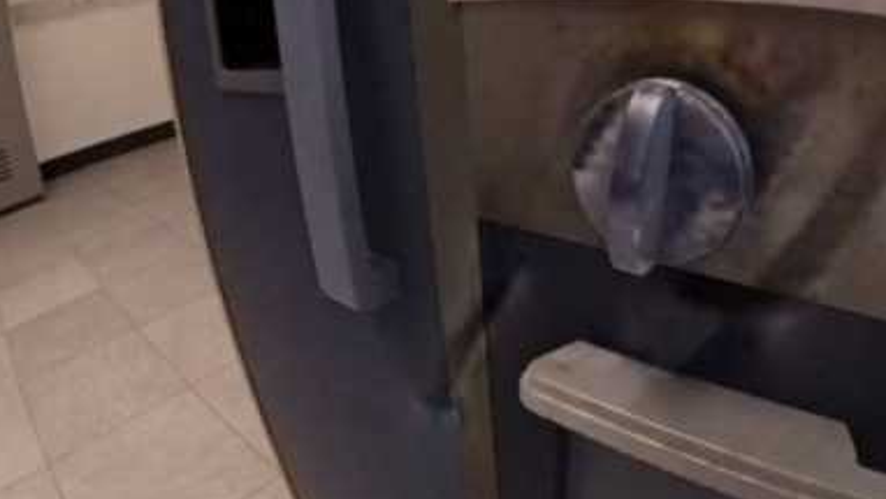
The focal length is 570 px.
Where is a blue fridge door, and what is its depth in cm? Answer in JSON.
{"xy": [267, 80], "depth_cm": 27.5}
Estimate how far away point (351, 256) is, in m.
0.236
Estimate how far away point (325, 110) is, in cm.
21.1
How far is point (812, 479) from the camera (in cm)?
12.9
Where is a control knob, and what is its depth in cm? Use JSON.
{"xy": [659, 163], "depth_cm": 14.3}
